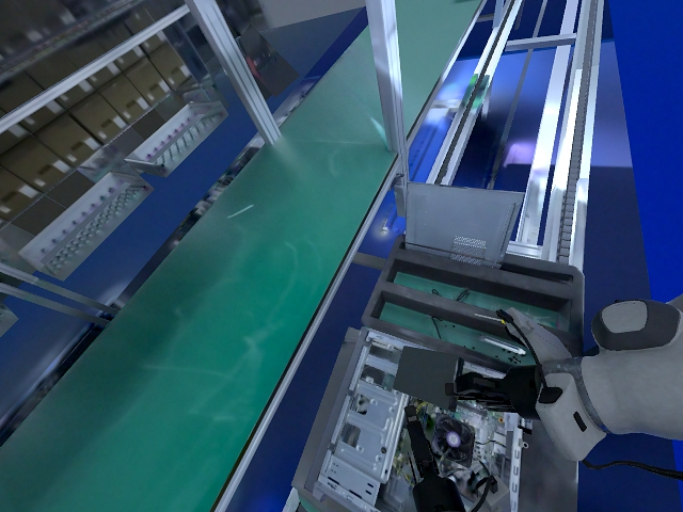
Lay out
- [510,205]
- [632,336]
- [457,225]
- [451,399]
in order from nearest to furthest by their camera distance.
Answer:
[632,336] → [451,399] → [510,205] → [457,225]

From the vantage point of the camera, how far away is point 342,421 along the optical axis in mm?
606

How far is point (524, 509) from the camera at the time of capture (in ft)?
1.853

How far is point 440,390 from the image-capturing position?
516 mm

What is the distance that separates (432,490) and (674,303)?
0.723 m

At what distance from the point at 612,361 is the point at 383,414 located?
16.96 inches

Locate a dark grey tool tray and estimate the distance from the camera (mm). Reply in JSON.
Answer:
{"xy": [521, 280], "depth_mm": 824}

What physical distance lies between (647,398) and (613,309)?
129 mm

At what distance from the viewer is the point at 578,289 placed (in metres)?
0.767

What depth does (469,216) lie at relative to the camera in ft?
2.747

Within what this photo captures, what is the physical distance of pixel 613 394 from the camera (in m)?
0.301

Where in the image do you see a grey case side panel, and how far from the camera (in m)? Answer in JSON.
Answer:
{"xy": [426, 224], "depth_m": 0.933}

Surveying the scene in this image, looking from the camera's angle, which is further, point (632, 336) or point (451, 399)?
point (451, 399)

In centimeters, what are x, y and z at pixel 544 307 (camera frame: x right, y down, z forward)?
(65.5, 16.7, 84.9)

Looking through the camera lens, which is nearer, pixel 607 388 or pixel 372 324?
pixel 607 388

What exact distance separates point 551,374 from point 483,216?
0.565 meters

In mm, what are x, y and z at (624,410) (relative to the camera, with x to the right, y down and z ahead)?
(315, 172, 293)

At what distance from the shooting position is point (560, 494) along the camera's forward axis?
0.562 metres

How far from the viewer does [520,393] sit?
1.253 feet
